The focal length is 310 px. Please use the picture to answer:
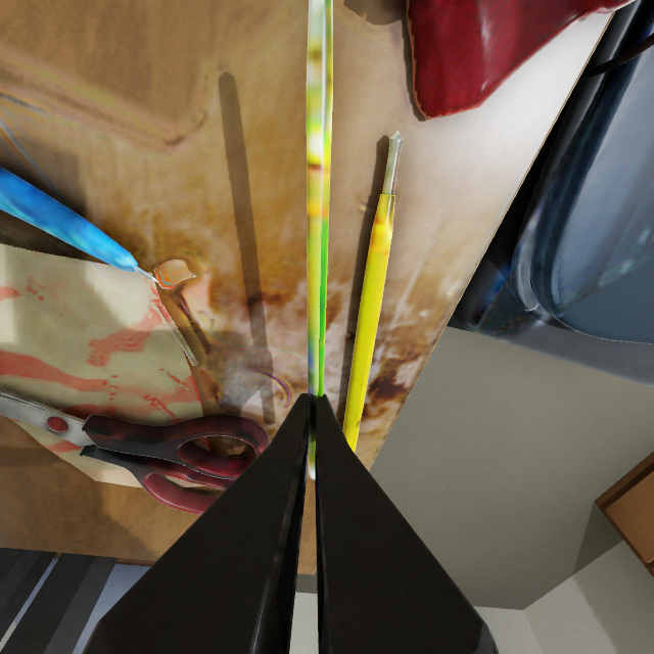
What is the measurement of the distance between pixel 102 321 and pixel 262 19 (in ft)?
0.393

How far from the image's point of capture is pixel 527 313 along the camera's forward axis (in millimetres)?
248

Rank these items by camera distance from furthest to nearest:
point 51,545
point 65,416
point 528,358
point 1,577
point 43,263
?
point 528,358 > point 1,577 > point 51,545 > point 65,416 > point 43,263

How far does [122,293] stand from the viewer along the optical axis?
0.401ft

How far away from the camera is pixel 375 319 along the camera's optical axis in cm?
12.5

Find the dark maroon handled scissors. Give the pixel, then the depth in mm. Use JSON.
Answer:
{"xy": [134, 441], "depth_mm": 150}

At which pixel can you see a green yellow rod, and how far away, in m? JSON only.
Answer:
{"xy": [322, 151], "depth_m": 0.064}

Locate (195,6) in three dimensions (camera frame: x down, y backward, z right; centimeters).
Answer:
(-8.7, -8.4, -3.6)

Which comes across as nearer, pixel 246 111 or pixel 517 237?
pixel 246 111

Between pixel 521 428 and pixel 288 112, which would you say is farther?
pixel 521 428

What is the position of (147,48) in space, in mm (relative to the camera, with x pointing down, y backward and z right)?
(-79, -88, -51)

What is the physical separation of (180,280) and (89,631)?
5.467 ft

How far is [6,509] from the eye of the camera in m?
0.196

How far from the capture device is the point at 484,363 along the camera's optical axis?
3.561 ft

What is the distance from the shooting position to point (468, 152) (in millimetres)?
103

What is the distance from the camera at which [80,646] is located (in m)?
1.167

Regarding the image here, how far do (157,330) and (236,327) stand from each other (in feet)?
0.108

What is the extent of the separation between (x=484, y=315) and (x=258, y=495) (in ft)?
0.817

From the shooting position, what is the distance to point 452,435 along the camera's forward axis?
4.170 ft
